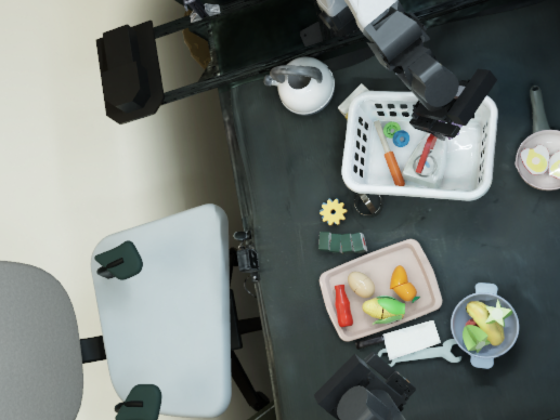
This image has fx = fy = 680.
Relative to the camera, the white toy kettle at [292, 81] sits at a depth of 1.50 metres.
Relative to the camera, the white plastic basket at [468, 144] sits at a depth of 1.36 metres.
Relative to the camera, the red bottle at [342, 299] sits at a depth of 1.36 metres.
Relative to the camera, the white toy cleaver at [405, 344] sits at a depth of 1.32 metres.
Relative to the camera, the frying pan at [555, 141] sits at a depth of 1.31 metres.
